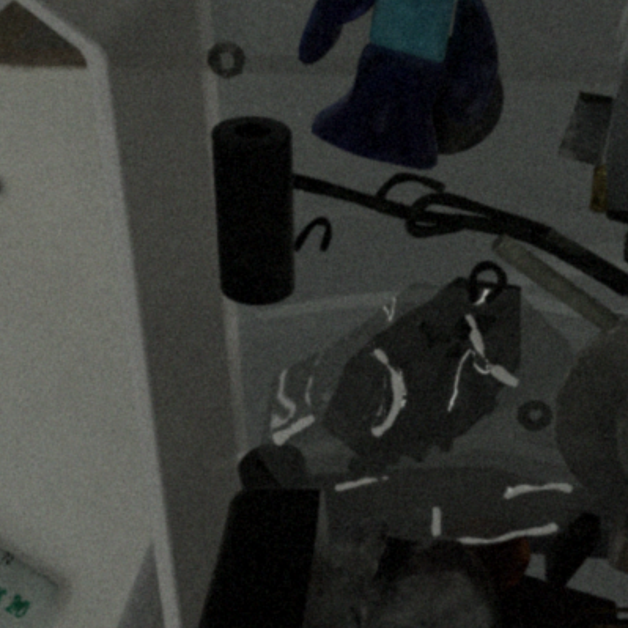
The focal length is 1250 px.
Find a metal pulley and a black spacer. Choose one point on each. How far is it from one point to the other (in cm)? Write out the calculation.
Metal pulley: at (625, 421), depth ≈ 19.5 cm
Black spacer: at (266, 173), depth ≈ 18.4 cm
Difference in the image plane ≈ 6.6 cm
Depth difference = 19.5 - 18.4 = 1.1 cm
Distance = √(difference in the image plane² + depth difference²) = √(6.6² + 1.1²) = 6.7 cm
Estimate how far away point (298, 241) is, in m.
0.201
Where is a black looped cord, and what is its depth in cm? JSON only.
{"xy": [501, 225], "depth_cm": 19.3}
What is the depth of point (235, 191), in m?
0.185
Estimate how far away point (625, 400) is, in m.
0.198
